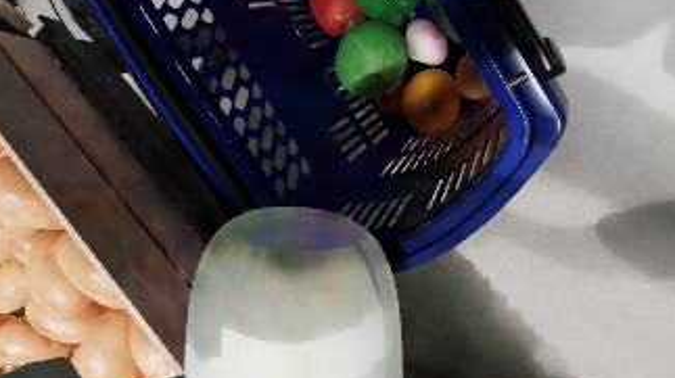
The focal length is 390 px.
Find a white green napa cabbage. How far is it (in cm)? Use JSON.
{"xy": [308, 356], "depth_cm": 9.4}
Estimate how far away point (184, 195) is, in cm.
42.8
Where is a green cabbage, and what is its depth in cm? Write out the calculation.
Position in the image: (366, 72)
Endpoints: (354, 93), (390, 23)
Size in pixels = √((390 − 354)² + (93 − 23)²) = 79 px
Physical size ≈ 10.1 cm
Distance = focal length × physical size / size in pixels = 390 × 10.1 / 79 = 49.9 cm
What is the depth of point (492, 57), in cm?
23.5
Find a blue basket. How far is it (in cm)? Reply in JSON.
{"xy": [306, 117], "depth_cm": 51.4}
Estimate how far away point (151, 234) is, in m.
0.36
